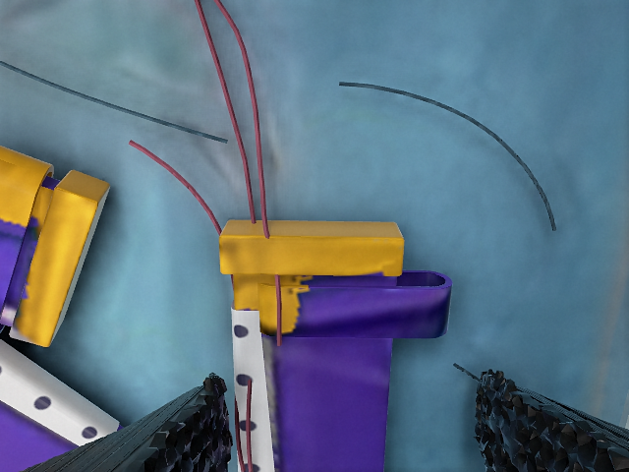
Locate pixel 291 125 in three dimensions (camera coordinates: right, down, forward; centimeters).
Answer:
(-0.5, -2.2, 10.6)

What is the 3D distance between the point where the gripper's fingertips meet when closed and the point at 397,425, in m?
0.023

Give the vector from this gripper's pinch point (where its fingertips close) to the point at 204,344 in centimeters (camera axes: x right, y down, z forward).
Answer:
(-3.3, -1.1, 1.1)

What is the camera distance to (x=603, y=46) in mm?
101

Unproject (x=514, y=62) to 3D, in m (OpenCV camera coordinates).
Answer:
(0.038, -0.033, 0.102)

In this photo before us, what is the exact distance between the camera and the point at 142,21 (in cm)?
10.0

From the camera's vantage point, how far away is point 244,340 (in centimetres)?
11.0

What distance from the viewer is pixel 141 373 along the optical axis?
123mm

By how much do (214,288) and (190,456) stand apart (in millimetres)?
43

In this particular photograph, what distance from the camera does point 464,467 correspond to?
0.130 m

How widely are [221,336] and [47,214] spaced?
44 millimetres

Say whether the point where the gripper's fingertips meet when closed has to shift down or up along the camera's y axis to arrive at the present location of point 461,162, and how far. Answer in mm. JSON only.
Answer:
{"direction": "up", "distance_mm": 50}

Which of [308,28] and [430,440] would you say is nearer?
[308,28]

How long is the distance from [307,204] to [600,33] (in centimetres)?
6.4

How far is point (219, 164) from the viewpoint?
0.355ft

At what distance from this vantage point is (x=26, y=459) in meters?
0.115

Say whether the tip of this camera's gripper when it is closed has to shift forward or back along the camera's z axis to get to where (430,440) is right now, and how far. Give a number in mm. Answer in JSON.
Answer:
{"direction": "forward", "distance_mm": 18}

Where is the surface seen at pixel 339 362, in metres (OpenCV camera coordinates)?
(0.005, 0.026, 0.112)

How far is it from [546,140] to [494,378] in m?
0.047

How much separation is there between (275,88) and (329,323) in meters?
0.047

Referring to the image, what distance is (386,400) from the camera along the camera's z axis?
11.5 cm

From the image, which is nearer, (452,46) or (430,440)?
(452,46)

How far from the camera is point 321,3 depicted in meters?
0.099

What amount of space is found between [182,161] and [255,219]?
0.062ft
